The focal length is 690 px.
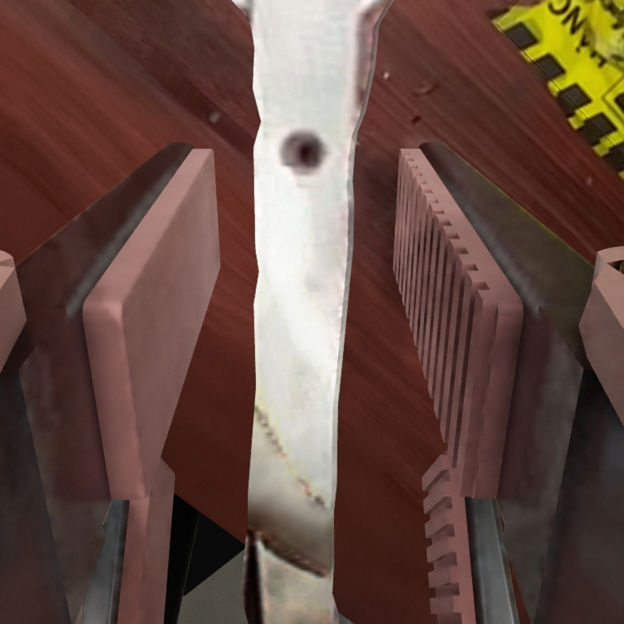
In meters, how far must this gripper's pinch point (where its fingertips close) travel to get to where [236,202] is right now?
0.193

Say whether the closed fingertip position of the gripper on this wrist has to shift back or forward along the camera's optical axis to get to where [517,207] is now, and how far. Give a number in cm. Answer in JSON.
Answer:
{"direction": "back", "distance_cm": 3.4}

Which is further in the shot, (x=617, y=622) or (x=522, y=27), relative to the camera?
(x=522, y=27)

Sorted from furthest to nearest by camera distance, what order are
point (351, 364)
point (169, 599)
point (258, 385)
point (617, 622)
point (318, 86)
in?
point (169, 599)
point (351, 364)
point (258, 385)
point (318, 86)
point (617, 622)

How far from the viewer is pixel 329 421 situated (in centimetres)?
12.3

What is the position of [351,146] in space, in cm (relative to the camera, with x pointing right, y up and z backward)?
(0.6, 2.5, -10.2)

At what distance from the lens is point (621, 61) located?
268 mm

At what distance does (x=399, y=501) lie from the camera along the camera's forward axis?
1.198ft

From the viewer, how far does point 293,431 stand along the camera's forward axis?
0.124 m

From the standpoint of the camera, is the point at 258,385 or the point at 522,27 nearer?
the point at 258,385

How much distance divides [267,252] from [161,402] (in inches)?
1.82

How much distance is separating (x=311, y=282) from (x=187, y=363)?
0.035 metres

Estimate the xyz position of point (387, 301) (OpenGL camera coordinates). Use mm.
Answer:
(35, 5, -314)

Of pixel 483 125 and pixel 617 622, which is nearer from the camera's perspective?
pixel 617 622

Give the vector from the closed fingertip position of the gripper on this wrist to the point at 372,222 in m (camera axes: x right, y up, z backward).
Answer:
(0.027, 0.023, -0.191)

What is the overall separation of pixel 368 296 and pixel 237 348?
6.6cm

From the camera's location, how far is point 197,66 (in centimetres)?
27.0

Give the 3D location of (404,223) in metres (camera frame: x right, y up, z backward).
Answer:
(0.013, 0.013, -0.098)

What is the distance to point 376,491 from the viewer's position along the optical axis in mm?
362

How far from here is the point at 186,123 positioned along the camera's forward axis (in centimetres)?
27.9

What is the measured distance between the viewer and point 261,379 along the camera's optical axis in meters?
0.119

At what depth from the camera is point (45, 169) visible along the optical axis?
287 mm

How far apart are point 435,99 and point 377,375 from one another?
13.0cm

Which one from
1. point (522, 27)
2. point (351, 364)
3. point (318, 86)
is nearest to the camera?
point (318, 86)

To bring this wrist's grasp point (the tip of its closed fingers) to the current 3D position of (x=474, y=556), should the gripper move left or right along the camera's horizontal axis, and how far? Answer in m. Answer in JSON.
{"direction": "right", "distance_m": 0.025}

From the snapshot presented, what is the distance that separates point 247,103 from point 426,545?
0.252 m

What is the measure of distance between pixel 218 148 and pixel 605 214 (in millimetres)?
167
